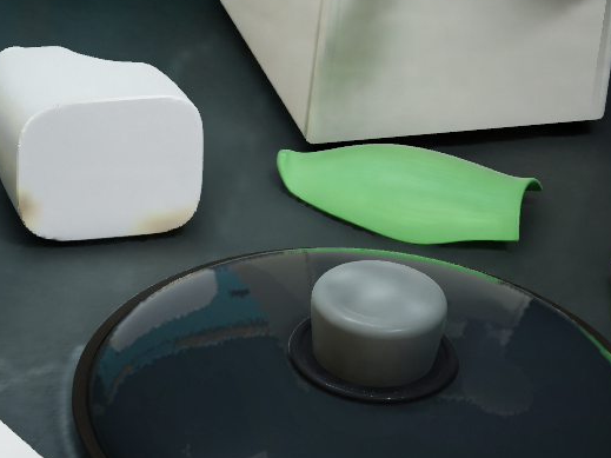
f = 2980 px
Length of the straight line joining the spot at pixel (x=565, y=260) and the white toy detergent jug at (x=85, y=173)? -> 108 millimetres.
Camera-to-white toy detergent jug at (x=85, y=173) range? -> 636 millimetres.
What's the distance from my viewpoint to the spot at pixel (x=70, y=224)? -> 640 millimetres.
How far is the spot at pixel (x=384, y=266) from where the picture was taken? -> 590 millimetres.
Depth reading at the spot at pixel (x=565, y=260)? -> 656 millimetres.
